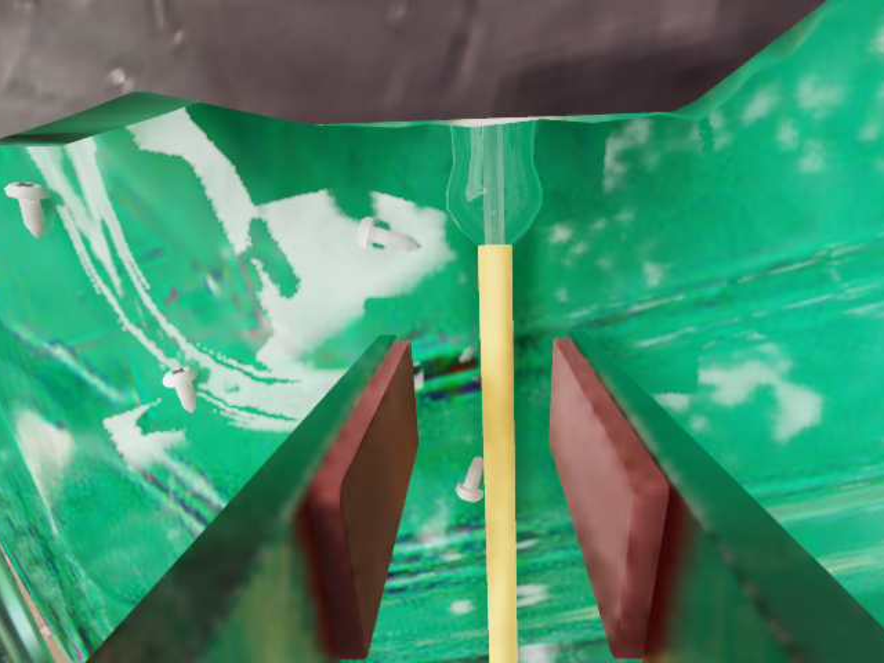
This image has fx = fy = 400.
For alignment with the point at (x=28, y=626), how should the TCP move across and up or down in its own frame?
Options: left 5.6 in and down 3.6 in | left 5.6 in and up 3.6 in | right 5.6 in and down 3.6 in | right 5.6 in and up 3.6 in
left 5.6 in and down 3.6 in
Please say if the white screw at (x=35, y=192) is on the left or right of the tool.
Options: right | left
left
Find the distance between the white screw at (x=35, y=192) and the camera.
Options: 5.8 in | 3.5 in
3.5 in
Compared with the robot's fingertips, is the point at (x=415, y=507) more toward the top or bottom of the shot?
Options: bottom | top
bottom
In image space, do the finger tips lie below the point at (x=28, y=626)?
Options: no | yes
no
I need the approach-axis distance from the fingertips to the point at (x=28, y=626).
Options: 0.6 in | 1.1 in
0.6 in
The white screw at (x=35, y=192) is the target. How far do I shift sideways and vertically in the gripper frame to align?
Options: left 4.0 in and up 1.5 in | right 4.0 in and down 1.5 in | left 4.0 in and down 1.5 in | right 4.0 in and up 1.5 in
left 4.0 in and up 1.5 in
